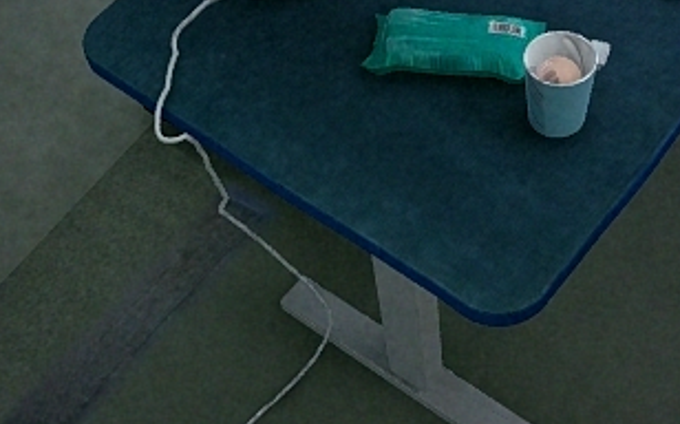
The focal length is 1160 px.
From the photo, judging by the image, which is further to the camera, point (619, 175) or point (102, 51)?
point (102, 51)

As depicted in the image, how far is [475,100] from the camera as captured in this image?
52.72 inches

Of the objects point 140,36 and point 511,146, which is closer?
point 511,146

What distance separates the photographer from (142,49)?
1441 millimetres

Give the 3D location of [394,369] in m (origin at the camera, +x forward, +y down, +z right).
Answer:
(2.005, 0.271, 0.093)

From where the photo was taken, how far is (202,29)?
1.450 metres

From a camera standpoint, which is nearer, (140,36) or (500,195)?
(500,195)

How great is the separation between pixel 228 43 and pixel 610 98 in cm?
46.7

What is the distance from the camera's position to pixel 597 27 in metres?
1.382

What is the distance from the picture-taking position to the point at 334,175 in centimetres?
130.1

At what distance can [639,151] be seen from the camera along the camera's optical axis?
50.20 inches

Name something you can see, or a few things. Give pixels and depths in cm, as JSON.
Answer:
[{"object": "green pack", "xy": [466, 34], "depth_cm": 134.7}, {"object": "light blue cup", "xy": [544, 107], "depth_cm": 124.9}]

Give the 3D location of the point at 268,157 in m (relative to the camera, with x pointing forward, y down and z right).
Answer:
(1.325, -0.062, -0.082)

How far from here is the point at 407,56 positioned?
1.350 metres

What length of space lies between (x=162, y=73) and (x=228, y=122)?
121 mm

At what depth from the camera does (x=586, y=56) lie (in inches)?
49.26

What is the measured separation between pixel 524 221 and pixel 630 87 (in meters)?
0.222

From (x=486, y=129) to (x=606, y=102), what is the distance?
5.48 inches
